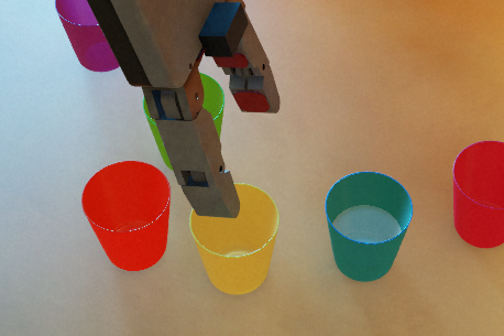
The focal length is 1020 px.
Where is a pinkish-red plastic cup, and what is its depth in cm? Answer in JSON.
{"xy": [500, 183], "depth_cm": 98.2}
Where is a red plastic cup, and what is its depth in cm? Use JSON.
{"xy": [108, 196], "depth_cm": 93.6}
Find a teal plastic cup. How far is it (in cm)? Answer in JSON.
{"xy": [362, 213], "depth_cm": 94.6}
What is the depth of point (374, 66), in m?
1.123
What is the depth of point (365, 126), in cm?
106.7
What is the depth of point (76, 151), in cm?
103.1
